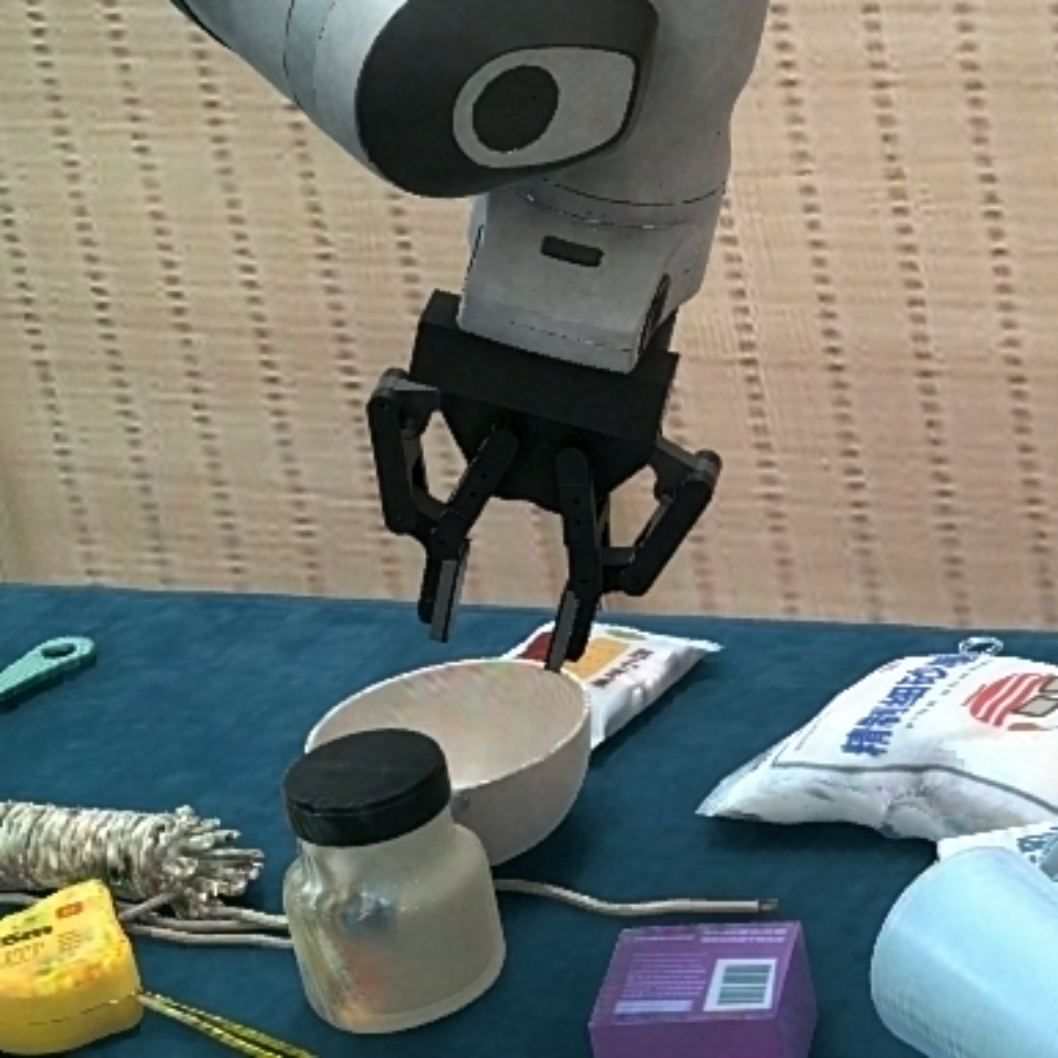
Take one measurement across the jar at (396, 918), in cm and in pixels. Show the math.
Physical span: about 8.0 cm
Edge pixels: (294, 947), (494, 892)
Span in the image = sqrt((494 - 294)^2 + (947 - 892)^2) = 207 px
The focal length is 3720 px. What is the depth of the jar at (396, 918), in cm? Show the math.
Distance = focal length * physical span / span in the image = 3720 * 8.0 / 207 = 143.8 cm
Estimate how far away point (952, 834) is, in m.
1.496
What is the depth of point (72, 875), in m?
1.566
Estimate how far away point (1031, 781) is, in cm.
148.5
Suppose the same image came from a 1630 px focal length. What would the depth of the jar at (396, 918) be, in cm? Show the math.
Distance = focal length * physical span / span in the image = 1630 * 8.0 / 207 = 63.0 cm
